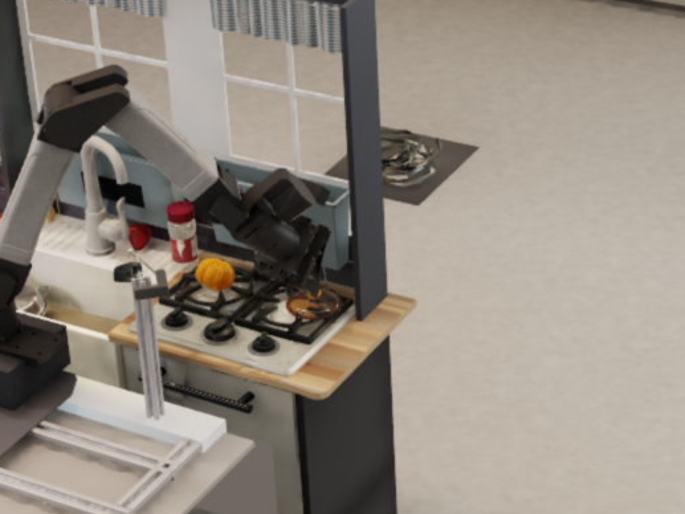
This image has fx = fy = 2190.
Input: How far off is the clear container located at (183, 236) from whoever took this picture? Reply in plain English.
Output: Estimated at 11.4 ft.
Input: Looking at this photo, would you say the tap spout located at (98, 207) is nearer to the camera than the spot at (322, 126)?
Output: yep
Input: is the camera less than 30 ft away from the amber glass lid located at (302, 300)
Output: yep
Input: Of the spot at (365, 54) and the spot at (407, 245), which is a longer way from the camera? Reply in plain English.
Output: The spot at (407, 245).
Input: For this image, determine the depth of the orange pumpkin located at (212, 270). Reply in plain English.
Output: Approximately 11.1 ft.
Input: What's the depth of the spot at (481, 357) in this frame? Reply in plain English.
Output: Looks like 13.9 ft.
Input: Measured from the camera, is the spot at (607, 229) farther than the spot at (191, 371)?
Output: yep
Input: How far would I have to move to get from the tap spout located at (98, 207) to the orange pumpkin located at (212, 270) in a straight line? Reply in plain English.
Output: roughly 0.9 ft
